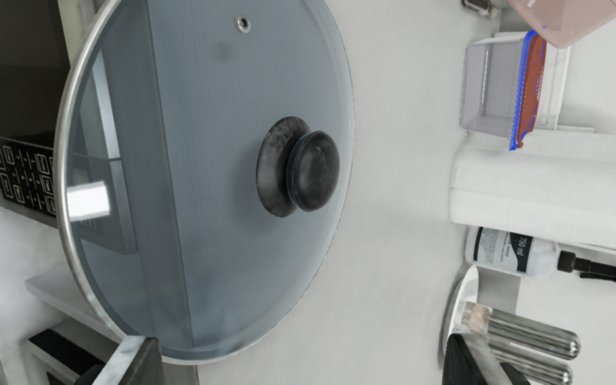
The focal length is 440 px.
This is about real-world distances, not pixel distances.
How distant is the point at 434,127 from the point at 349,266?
0.255 m

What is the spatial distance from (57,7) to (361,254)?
34.2 cm

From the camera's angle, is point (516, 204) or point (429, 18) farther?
point (516, 204)

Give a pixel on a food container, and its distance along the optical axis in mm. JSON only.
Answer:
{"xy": [486, 103], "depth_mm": 652}

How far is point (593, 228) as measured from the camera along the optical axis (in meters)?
0.611

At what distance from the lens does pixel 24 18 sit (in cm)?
35.8

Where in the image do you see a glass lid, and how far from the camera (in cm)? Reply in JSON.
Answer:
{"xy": [200, 165], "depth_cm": 20.8}

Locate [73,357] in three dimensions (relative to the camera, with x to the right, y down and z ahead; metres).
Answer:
(-0.305, 0.214, 0.572)

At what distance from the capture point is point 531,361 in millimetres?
818

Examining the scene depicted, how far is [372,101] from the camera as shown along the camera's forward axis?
0.416 meters

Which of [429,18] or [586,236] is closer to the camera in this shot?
[429,18]

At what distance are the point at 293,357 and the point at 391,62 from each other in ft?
0.960

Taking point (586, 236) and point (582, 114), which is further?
point (582, 114)

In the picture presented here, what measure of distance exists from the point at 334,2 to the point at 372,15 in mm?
68

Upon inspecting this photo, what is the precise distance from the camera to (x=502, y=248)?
829 mm

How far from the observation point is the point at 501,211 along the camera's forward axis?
0.675 metres

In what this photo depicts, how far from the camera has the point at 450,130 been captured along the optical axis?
0.655m

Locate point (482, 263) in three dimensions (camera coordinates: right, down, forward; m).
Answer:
(0.343, 0.139, 0.862)

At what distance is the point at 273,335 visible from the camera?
1.112ft
